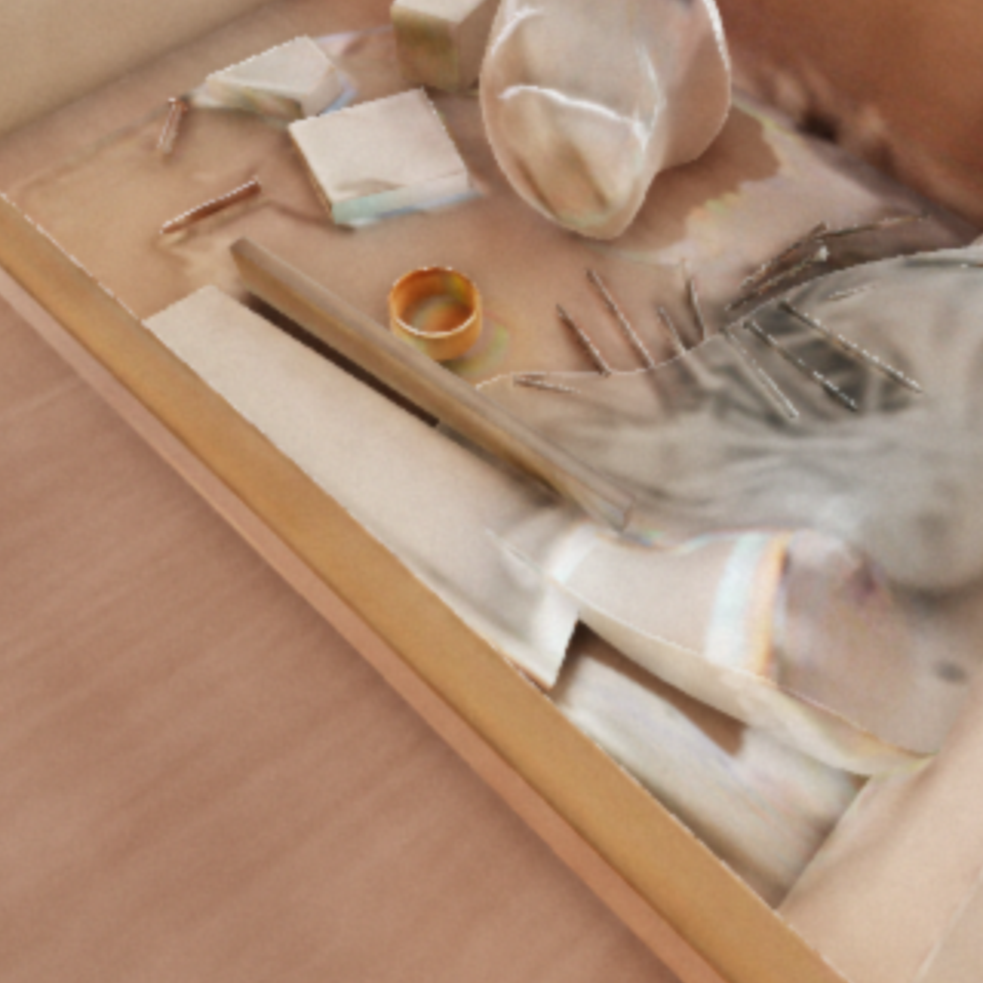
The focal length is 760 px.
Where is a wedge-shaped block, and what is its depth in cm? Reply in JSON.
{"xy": [268, 81], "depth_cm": 27.2}
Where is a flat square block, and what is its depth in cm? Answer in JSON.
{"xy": [400, 173], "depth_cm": 25.7}
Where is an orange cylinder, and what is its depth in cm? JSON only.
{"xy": [434, 308], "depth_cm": 24.0}
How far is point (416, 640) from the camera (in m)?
0.112
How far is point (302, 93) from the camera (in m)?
0.270
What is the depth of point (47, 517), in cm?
21.8
